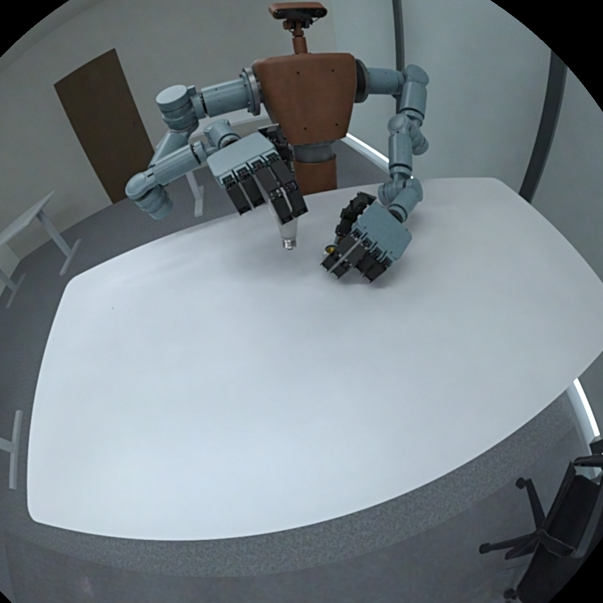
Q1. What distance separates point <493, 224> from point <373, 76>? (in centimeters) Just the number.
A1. 59.5

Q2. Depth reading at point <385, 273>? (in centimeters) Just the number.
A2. 56.6

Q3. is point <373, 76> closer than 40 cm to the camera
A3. No

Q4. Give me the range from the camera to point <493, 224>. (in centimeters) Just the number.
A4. 67.1

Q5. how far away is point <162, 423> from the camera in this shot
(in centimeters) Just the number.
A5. 39.1

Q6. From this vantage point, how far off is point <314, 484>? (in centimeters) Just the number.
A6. 32.2

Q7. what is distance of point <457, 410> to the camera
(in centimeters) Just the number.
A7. 36.7

